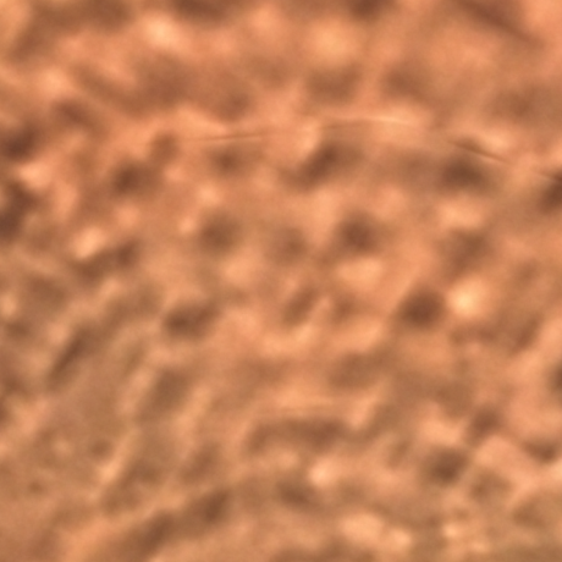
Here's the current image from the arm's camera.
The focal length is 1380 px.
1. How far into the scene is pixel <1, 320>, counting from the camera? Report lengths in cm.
9.7
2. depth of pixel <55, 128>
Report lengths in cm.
9.2
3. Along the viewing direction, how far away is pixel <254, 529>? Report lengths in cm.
10.1
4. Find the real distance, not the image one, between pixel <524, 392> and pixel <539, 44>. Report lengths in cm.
2.4
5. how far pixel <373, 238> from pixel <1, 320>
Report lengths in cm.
2.6
